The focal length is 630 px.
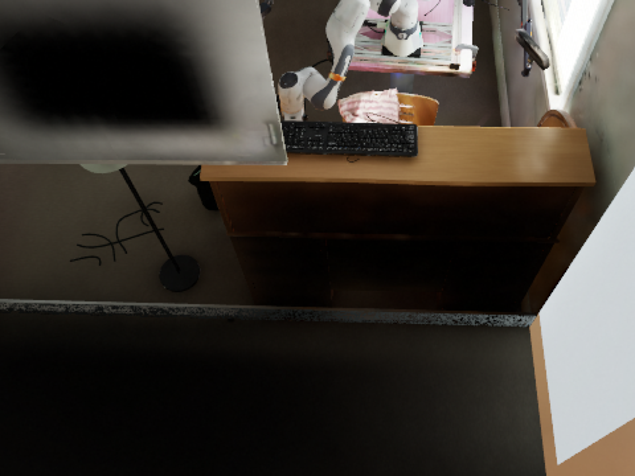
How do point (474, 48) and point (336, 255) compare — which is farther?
point (474, 48)

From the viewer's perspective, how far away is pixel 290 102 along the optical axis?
7.595 ft

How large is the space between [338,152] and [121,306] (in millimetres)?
1503

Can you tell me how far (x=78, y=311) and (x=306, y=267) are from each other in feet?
3.83

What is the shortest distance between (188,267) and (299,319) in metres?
0.62

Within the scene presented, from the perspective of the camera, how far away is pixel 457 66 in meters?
2.74

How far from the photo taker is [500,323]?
9.525 ft

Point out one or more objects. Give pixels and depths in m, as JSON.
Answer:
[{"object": "black keyboard", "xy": [405, 142], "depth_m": 2.041}]

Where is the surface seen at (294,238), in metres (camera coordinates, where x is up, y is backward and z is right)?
(-0.003, -2.444, -0.089)

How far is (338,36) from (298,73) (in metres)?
0.20

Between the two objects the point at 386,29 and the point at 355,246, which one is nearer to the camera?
the point at 355,246

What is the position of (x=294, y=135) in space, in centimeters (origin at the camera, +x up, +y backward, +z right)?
(33.5, -207.5, -7.5)

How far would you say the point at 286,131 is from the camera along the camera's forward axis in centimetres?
208.9

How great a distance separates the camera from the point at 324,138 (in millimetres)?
2067

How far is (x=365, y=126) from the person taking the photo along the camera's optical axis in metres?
2.08

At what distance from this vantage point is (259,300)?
300.5cm

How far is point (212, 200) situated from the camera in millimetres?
3204

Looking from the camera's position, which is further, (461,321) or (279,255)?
(461,321)
